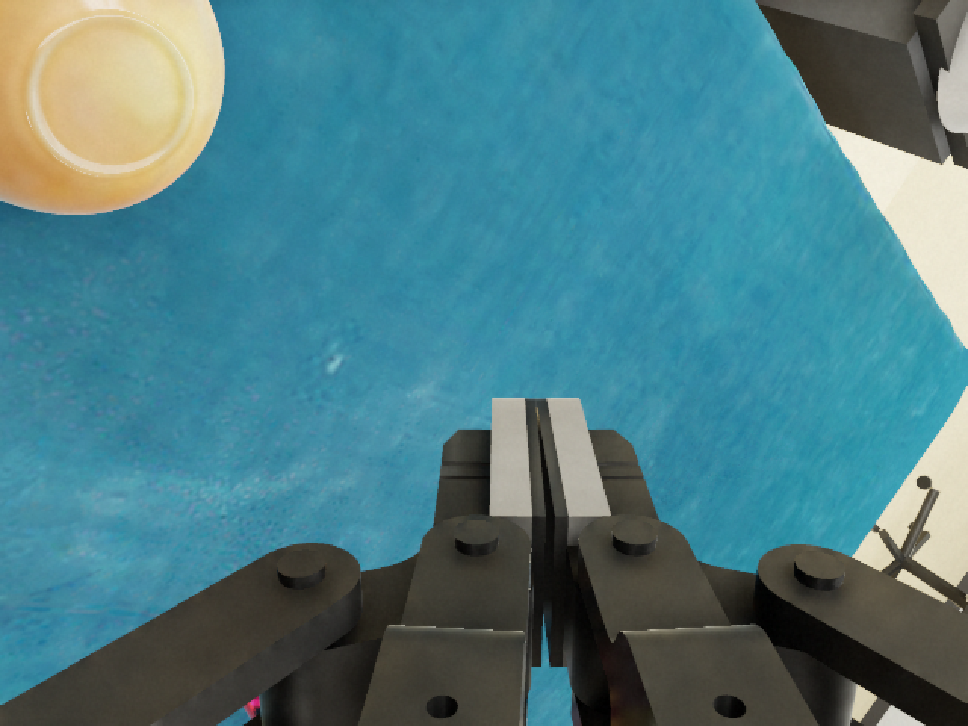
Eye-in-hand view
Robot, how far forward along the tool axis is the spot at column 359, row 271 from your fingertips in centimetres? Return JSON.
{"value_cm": 20.3}
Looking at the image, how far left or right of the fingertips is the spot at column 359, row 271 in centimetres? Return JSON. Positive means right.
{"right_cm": -5.4}
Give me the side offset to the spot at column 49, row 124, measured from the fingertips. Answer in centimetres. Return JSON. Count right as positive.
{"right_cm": -9.8}
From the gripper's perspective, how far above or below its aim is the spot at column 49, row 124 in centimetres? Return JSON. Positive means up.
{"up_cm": 4.3}
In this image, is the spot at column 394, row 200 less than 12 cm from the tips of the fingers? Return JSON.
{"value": false}
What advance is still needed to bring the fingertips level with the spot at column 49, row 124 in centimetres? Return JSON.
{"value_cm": 7.0}
